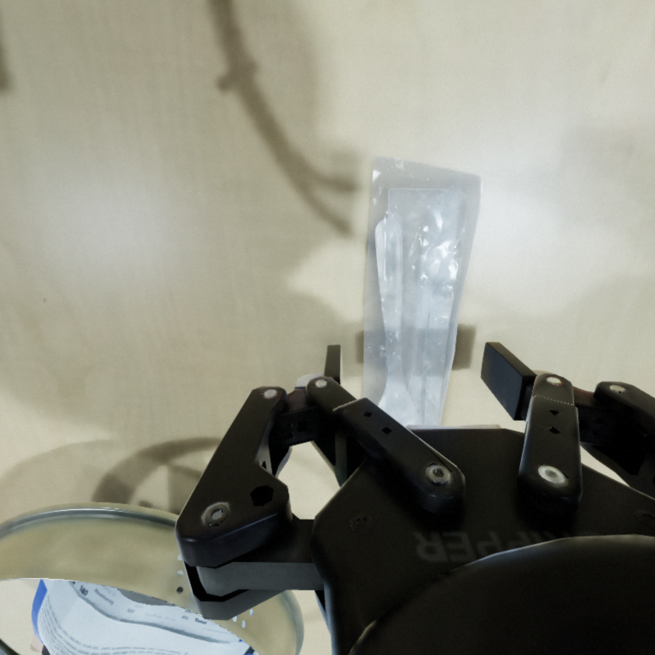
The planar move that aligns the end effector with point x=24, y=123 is 18.3 cm left and 11.2 cm up.
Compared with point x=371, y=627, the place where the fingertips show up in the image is higher.
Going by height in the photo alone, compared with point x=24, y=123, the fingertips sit lower.
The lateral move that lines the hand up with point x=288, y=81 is 6.0 cm left.
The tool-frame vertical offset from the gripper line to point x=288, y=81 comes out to 12.7 cm up.
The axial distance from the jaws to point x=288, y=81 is 0.9 cm.
